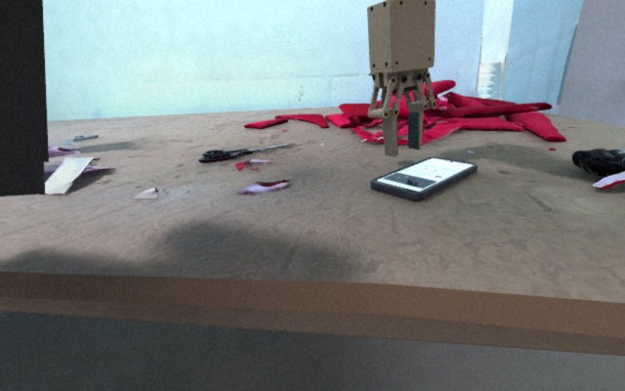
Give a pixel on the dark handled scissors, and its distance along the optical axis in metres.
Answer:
(219, 156), 0.643 metres

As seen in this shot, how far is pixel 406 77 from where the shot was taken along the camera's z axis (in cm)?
41.6

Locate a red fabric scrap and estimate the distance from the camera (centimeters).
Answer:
[495, 126], 76.5 centimeters

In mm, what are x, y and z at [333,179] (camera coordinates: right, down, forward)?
(33, -25, 493)

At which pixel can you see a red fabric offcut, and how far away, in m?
[433, 136], 0.726 m

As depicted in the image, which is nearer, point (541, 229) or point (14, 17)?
point (14, 17)

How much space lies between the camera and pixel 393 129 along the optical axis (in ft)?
1.437

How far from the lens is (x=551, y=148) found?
1.933 feet

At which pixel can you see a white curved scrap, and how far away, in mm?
[71, 168], 534 mm

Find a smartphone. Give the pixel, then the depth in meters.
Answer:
(434,175), 0.447 meters

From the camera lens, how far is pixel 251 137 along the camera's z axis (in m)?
0.867

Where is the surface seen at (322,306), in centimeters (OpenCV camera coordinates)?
(0.9, 9.2, 26.4)

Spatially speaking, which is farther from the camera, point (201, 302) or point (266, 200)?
point (266, 200)

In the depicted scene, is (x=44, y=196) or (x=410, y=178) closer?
(x=410, y=178)

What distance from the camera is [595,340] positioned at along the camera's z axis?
1.036ft

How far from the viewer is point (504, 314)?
0.777ft

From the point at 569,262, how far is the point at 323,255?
0.666ft

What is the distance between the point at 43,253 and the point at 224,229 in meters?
0.179

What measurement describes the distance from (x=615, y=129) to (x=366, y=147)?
56.8 centimetres

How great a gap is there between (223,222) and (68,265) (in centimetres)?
14.8

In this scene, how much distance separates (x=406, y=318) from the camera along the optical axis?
0.339 metres

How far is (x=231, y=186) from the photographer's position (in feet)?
1.604
